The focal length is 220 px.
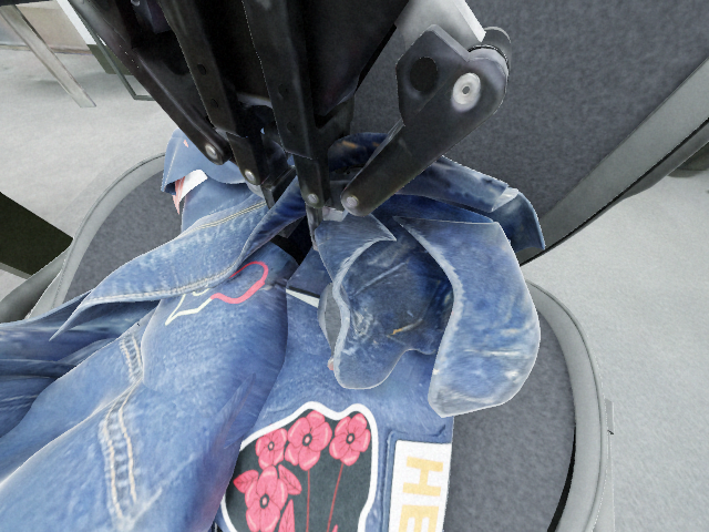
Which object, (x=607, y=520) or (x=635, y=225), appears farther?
(x=635, y=225)

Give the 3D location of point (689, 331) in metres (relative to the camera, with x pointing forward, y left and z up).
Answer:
(0.769, -1.175, -0.231)

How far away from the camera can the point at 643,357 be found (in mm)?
711

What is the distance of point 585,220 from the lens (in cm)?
21.9

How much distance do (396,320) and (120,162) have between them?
5.209 ft

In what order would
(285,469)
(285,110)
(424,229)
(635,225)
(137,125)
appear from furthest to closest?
(137,125)
(635,225)
(285,469)
(424,229)
(285,110)

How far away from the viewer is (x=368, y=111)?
26.0 centimetres

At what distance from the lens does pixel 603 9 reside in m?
0.155

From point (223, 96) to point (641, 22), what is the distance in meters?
0.277

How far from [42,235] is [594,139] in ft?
2.398

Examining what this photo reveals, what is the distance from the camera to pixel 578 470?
0.157m

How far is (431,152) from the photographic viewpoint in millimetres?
59

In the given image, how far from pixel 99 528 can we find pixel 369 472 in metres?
0.131

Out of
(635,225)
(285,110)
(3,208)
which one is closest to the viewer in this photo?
(285,110)

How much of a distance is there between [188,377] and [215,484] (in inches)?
3.05

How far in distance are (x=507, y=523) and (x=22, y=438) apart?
1.110 ft

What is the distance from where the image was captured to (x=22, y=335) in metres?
0.160

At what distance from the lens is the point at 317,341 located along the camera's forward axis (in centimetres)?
18.1

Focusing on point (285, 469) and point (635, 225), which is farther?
point (635, 225)

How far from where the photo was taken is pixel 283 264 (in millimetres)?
142

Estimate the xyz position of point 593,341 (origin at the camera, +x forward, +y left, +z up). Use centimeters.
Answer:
(72.8, -79.2, -25.2)

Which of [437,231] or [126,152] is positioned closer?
[437,231]

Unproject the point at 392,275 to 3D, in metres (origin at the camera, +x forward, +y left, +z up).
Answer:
(0.137, -0.024, -0.006)
